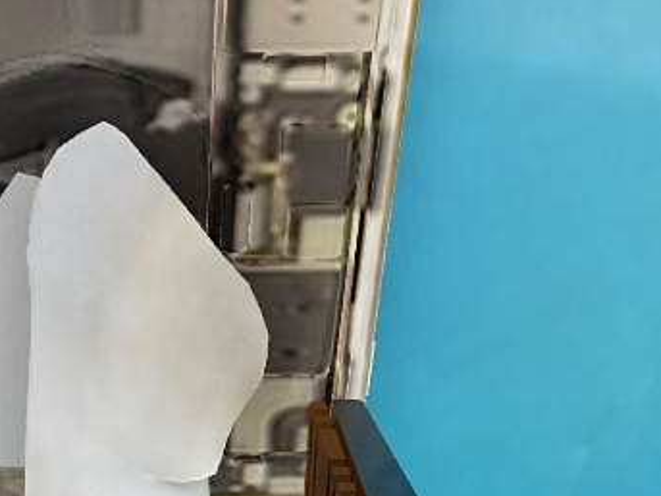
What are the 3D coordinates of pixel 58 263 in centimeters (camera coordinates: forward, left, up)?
(17.6, 3.3, -0.2)

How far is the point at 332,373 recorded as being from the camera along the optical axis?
0.689 ft

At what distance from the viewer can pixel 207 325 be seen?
0.607ft

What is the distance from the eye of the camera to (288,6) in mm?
171

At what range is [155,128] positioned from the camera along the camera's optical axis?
182 mm

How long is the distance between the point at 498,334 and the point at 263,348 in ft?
0.130

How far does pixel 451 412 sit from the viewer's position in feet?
0.722

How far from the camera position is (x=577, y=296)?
0.687 feet

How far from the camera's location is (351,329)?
0.200 meters

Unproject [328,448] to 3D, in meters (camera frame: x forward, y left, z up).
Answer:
(0.177, 0.000, -0.024)

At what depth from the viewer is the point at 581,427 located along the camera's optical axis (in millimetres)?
225

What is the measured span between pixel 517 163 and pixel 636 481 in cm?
6.4
